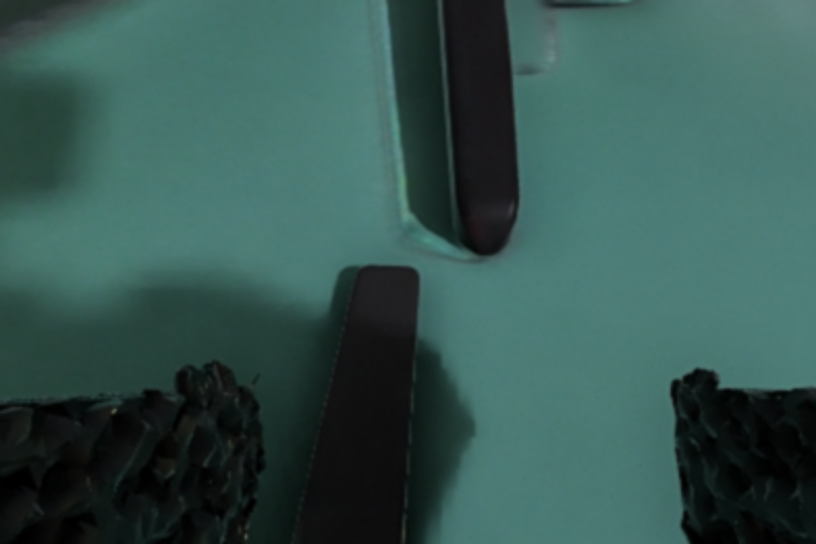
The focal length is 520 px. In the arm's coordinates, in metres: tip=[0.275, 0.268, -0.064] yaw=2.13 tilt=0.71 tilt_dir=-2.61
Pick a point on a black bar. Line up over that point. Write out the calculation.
Black bar: pixel (378, 335)
Spot straight below the gripper: (451, 478)
Gap right in the image ≈ -0.015 m
Gap up in the image ≈ 0.026 m
Image right, in the arm's axes = (cos(yaw), sin(yaw)) = (cos(2.13), sin(2.13)) = (-0.531, 0.848)
Image up, in the arm's axes = (-sin(yaw), cos(yaw)) = (-0.848, -0.531)
Move = gap right × image right + gap up × image up = -0.015 × (-0.531, 0.848) + 0.026 × (-0.848, -0.531) = (-0.014, -0.027) m
Target = tip + move = (0.275, 0.268) + (-0.014, -0.027) = (0.261, 0.241) m
Length of the move = √((-0.014)² + (-0.027)²) = 0.030 m
Already lined up (within 0.02 m)? 0.030 ≥ 0.02, so no
